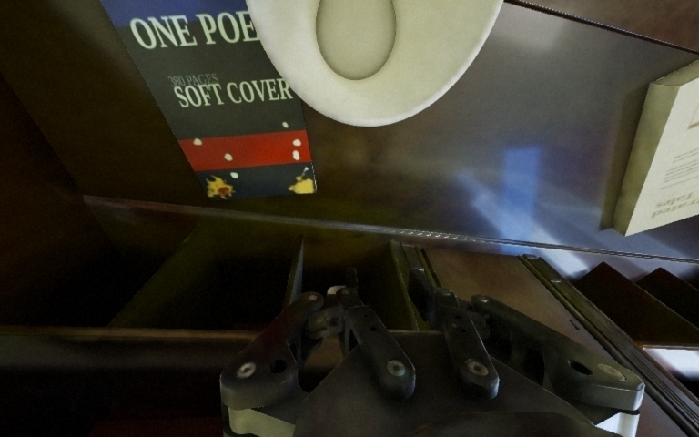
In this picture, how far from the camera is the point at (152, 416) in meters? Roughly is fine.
~0.27 m.
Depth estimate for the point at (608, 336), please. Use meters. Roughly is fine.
~0.22 m.
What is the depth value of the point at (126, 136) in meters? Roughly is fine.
~0.19 m.
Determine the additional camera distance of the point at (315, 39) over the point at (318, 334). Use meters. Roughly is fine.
~0.04 m.
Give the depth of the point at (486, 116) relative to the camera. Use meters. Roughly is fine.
~0.20 m.
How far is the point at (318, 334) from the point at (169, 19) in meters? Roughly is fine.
~0.21 m.
